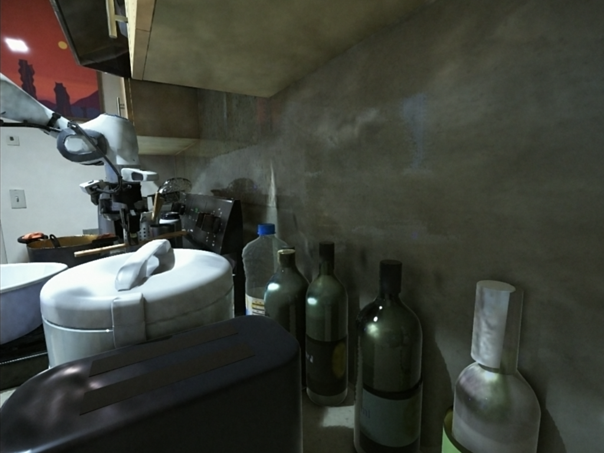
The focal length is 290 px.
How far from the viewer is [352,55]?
0.466 meters

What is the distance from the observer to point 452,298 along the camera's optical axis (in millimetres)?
352

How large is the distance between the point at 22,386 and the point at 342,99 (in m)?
0.540

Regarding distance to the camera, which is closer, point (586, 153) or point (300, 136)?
point (586, 153)

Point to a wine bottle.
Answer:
(496, 403)

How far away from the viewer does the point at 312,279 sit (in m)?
0.624

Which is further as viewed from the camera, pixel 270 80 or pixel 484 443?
pixel 270 80

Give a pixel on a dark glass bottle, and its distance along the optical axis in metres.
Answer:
[377,326], 0.360 metres

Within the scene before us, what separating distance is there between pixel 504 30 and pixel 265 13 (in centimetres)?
26.8

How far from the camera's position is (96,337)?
1.144ft

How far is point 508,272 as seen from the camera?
29.8cm

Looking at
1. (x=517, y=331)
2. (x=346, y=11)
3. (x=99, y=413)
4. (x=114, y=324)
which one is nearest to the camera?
(x=99, y=413)

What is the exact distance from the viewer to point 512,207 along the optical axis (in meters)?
0.290

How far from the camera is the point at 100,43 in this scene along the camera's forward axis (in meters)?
1.099

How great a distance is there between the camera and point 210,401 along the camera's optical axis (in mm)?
266

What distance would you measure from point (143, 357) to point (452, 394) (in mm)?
364

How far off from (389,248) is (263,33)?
357 millimetres

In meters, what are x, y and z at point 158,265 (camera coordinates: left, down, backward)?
(0.243, 0.067, -0.501)

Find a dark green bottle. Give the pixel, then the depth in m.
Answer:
[332, 340], 0.478 m

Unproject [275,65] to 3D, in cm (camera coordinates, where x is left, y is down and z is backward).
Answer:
(4.8, -29.1, -53.2)
